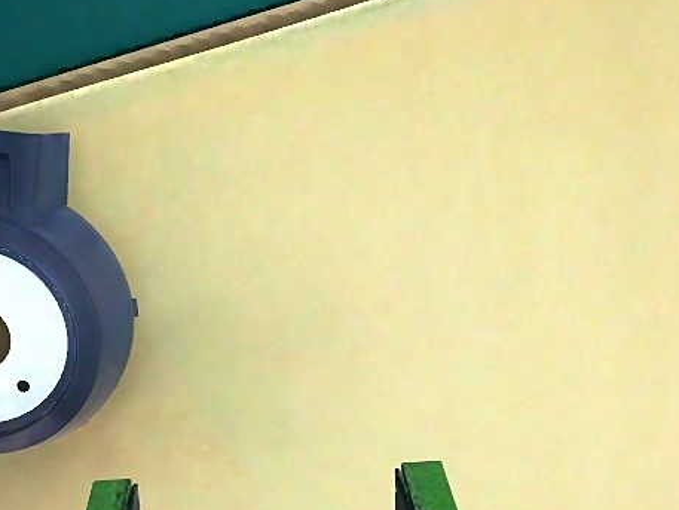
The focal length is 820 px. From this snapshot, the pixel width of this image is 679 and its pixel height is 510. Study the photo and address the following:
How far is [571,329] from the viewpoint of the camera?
29.8 centimetres

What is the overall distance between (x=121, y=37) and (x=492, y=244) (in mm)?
182

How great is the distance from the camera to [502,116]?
28.1 centimetres

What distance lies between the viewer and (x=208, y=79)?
0.270 m

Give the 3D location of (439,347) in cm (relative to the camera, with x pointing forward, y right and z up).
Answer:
(29.5, 3.5, -3.3)

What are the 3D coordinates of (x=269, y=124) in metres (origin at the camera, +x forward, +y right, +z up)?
(0.275, -0.023, 0.043)

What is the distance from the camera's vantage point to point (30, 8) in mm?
346

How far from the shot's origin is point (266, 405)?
0.295m

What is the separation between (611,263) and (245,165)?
0.130 metres

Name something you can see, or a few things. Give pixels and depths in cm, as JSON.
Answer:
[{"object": "dark housing", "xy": [79, 314], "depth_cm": 25.2}]

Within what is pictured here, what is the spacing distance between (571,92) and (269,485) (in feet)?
0.565

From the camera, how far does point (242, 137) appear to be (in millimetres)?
275

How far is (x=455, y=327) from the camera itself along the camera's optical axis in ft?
0.966

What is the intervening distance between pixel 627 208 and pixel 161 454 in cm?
18.5

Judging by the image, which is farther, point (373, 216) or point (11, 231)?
point (373, 216)

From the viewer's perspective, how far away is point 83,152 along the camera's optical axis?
0.271m

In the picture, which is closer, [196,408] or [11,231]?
[11,231]
